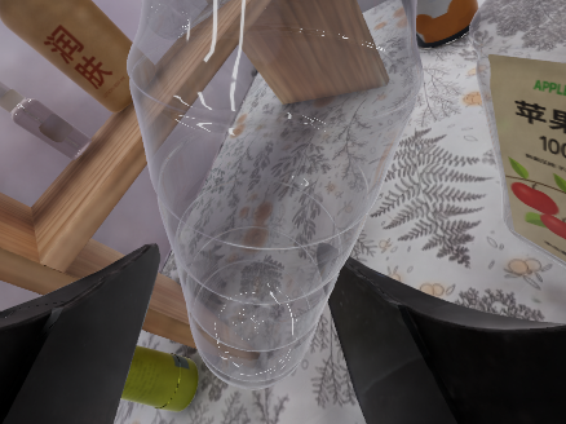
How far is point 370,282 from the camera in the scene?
0.10m

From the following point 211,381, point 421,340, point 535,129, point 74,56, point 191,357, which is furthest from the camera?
point 191,357

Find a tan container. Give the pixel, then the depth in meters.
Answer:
(45, 4), 0.191 meters

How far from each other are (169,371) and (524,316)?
0.29 meters

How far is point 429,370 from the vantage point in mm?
76

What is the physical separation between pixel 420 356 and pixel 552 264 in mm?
200

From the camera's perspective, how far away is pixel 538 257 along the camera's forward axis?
22.5cm

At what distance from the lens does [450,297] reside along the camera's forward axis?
0.783 feet

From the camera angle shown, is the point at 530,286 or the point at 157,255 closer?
the point at 157,255

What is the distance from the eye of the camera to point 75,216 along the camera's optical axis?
151 millimetres

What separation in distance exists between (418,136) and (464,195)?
0.296ft

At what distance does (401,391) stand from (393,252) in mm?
198

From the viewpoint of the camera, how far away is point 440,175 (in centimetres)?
29.0

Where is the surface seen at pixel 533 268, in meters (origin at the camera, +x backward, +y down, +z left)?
(-0.224, 0.033, -0.163)

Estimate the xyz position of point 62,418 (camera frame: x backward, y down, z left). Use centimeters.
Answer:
(-7.2, 5.3, 5.9)

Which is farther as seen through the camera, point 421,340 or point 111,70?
point 111,70

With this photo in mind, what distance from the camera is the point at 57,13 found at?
7.79 inches

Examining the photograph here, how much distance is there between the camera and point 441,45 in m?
0.37
